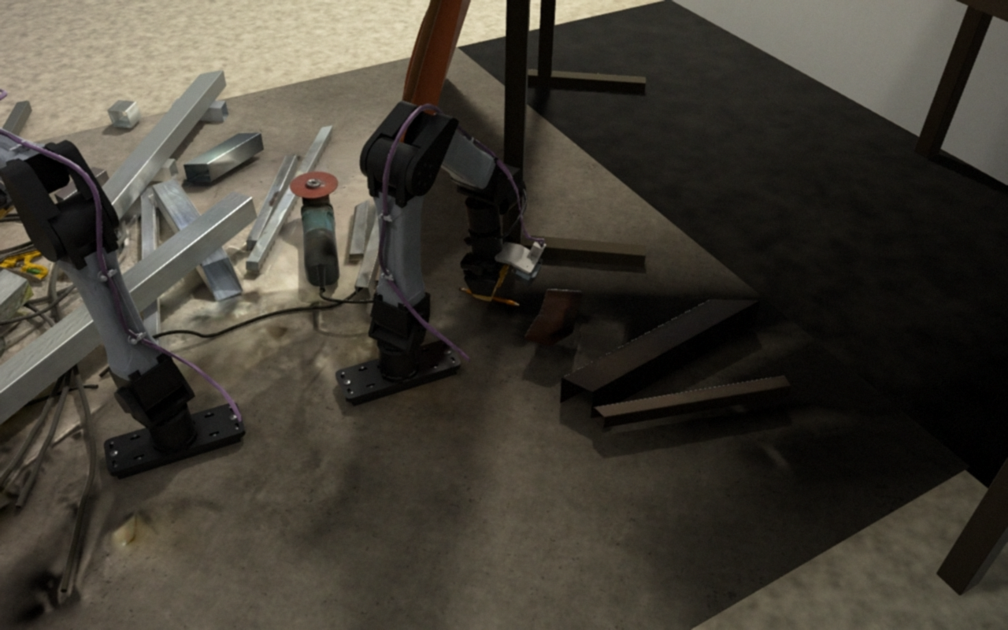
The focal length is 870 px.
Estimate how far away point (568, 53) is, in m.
2.40
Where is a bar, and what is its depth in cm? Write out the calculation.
Location: (732, 390)
Edges: (593, 418), (790, 385)
Size in the image = √((790 - 593)² + (418 - 385)²) = 200 px
Actual size ≈ 32.1 cm
Depth = focal length × actual size / size in the image = 870 × 32.1 / 200 = 139.6 cm
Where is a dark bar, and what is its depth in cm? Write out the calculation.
Location: (654, 355)
Edges: (649, 331), (671, 373)
Size in the image = √((671 - 649)² + (373 - 331)²) = 47 px
Actual size ≈ 8.0 cm
Depth = focal length × actual size / size in the image = 870 × 8.0 / 47 = 148.1 cm
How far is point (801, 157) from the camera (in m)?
2.00
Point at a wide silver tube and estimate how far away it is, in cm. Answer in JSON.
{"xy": [150, 157], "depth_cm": 180.7}
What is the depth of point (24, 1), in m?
2.62
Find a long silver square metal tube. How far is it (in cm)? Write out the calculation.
Location: (176, 256)
Edges: (177, 233), (201, 262)
Size in the image = √((201 - 177)² + (262 - 233)²) = 38 px
Actual size ≈ 6.7 cm
Depth = focal length × actual size / size in the image = 870 × 6.7 / 38 = 153.4 cm
